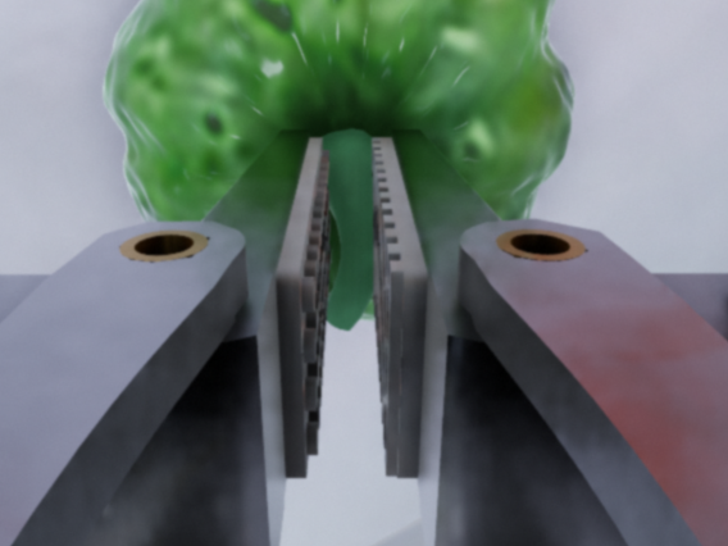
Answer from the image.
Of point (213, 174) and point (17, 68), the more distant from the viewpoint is point (17, 68).
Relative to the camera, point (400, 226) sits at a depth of 6.7 cm.
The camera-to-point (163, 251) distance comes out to 4.9 cm.
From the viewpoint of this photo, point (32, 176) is 16.0 cm away.
